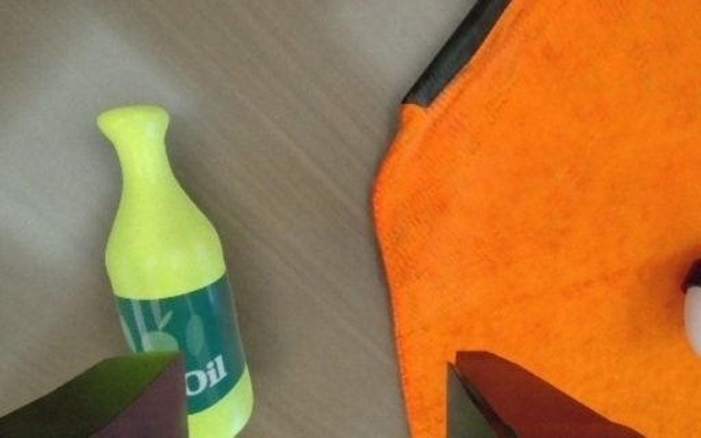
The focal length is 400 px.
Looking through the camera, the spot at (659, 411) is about 8in away.
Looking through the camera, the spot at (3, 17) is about 5in away.
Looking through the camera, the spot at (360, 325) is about 6in away.
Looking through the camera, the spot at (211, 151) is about 5in away.
